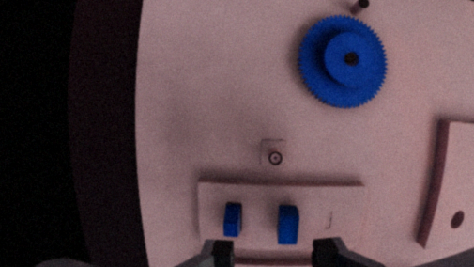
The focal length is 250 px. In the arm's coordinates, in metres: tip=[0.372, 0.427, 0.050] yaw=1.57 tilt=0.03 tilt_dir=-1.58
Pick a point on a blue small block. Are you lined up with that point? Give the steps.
Blue small block: pixel (232, 227)
Going straight down, the gripper lands at: (271, 219)
Gap right in the image ≈ -0.025 m
Gap up in the image ≈ 0.003 m
Image right, in the arm's axes = (cos(yaw), sin(yaw)) = (cos(1.57), sin(1.57)) = (0.001, 1.000)
Image up, in the arm's axes = (-sin(yaw), cos(yaw)) = (-1.000, 0.001)
Move = gap right × image right + gap up × image up = -0.025 × (0.001, 1.000) + 0.003 × (-1.000, 0.001) = (-0.003, -0.025) m
New position = tip + move = (0.372, 0.427) + (-0.003, -0.025) = (0.369, 0.402) m
Distance to move = √((-0.003)² + (-0.025)²) = 0.025 m
Lined up (within 0.02 m)? 0.025 ≥ 0.02, so no
